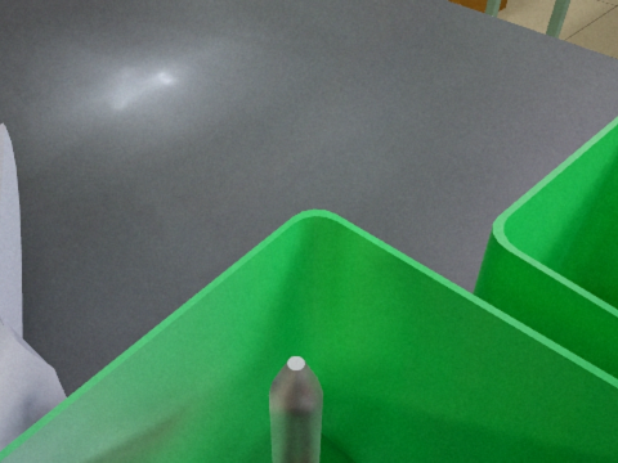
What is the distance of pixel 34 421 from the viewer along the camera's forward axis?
0.939 feet

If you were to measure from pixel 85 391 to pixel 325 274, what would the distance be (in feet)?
0.388

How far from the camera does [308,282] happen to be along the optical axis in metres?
0.258

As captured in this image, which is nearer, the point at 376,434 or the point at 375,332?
the point at 375,332

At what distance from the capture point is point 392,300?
0.229 metres

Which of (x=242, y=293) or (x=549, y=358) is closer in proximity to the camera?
(x=549, y=358)

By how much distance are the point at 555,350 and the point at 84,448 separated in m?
0.167

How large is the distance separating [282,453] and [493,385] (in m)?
0.166

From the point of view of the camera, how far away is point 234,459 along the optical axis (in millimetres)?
300

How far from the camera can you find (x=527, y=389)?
20.1 cm

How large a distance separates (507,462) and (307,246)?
0.414 ft

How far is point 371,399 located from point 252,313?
9.6 centimetres

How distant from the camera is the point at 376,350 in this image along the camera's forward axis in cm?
25.9

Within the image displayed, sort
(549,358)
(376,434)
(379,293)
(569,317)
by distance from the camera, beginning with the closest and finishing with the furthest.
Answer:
(549,358)
(569,317)
(379,293)
(376,434)

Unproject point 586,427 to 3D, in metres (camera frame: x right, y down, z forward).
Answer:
(0.096, 0.068, 0.191)

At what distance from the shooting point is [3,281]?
1.183ft

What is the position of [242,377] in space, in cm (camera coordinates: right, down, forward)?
(-3.2, 7.1, 25.8)

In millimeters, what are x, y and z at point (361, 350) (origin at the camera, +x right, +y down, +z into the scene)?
(26, 59, 269)

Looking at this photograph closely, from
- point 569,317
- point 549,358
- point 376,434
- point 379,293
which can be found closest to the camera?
point 549,358

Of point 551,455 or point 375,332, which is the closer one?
point 551,455

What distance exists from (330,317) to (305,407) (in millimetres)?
212

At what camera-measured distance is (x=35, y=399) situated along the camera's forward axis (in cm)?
29.2

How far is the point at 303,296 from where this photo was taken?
26.4 cm
